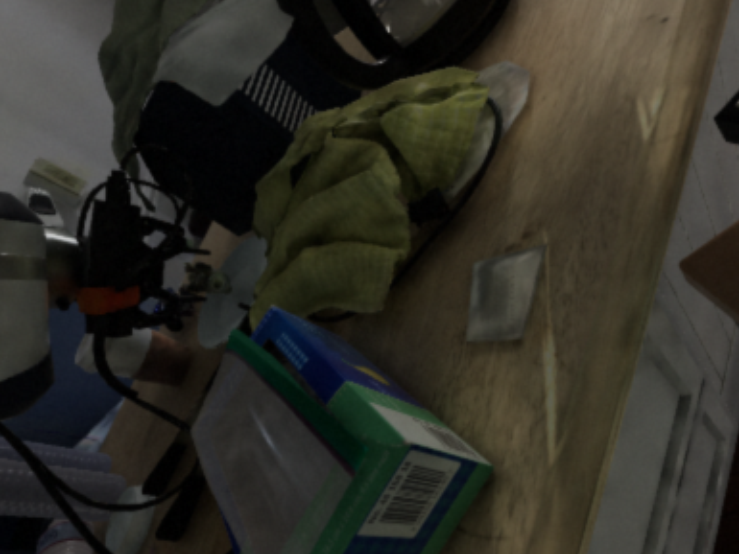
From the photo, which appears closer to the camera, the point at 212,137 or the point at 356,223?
the point at 356,223

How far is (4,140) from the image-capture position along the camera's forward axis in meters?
1.123

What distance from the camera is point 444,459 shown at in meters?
0.206

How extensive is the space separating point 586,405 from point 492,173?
0.202m

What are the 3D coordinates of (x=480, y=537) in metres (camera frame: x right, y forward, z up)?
(0.062, 0.220, -0.147)

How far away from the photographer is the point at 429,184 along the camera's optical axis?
0.377 m

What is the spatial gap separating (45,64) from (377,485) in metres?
1.835

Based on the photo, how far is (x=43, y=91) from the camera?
1.356 meters

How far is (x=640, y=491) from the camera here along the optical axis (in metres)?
0.323

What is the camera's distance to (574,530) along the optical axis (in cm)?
19.7

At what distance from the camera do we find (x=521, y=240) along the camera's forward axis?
0.974 ft

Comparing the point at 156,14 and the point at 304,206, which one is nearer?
the point at 304,206

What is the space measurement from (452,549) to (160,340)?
1.654 feet

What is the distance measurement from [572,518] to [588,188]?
0.657 feet

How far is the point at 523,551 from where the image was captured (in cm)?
20.3

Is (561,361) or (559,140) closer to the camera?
(561,361)

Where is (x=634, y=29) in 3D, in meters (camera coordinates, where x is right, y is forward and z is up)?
(0.191, 0.315, 0.176)
